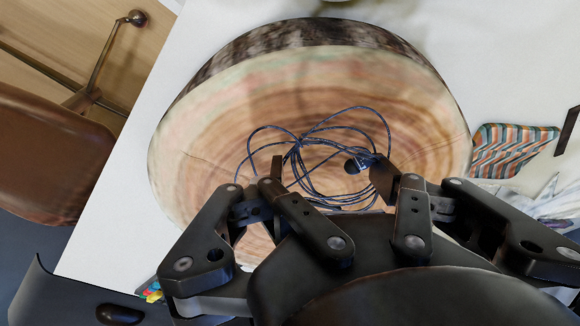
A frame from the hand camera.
**Which way should you move, and how far in each direction, so you point directly at the flat dark strip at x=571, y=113? Answer in centimetres.**
31.8 cm to the right / 1.3 cm up

**Please find the distance between the chevron patterned case at x=513, y=149 and the gripper's fingertips. Answer in centimetres.**
30.0 cm

**how far forward must the claw go to be level with the flat dark strip
Answer in centimetres.**
11.5 cm

